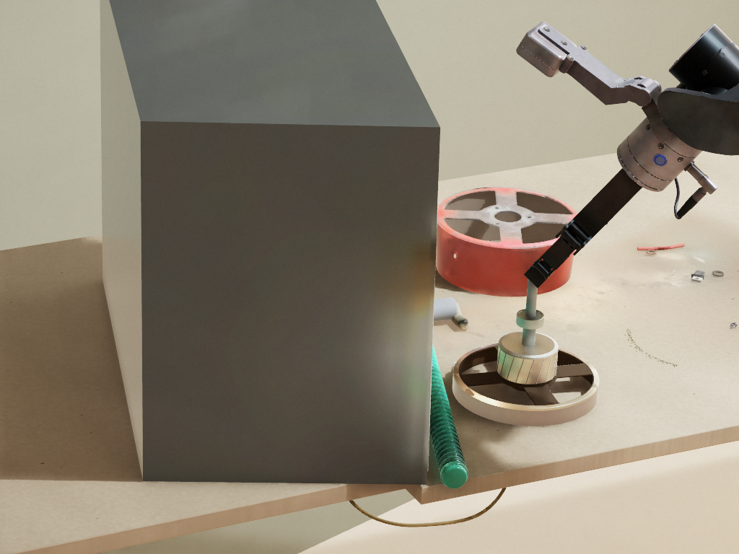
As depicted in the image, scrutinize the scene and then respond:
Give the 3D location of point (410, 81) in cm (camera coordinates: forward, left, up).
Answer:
(247.4, -3.6, 17.2)

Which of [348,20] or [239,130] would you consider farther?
[348,20]

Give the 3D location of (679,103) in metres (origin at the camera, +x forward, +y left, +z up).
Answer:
(2.438, -0.268, 0.150)

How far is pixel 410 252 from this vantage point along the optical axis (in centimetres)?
242.4

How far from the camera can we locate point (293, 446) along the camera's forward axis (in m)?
2.49

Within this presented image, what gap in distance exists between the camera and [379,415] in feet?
8.15

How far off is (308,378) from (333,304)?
0.07m

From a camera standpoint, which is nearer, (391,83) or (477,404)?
(391,83)

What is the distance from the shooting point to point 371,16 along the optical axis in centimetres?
262.1

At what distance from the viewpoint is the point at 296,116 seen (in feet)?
7.83

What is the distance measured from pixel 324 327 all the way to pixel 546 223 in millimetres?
517

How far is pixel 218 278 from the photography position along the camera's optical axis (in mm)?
2424

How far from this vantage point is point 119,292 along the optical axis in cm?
266.5

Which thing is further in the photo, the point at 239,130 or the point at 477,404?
the point at 477,404

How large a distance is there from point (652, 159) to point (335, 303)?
315 mm

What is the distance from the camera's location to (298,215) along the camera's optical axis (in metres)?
2.40

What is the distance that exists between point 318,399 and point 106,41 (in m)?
0.44
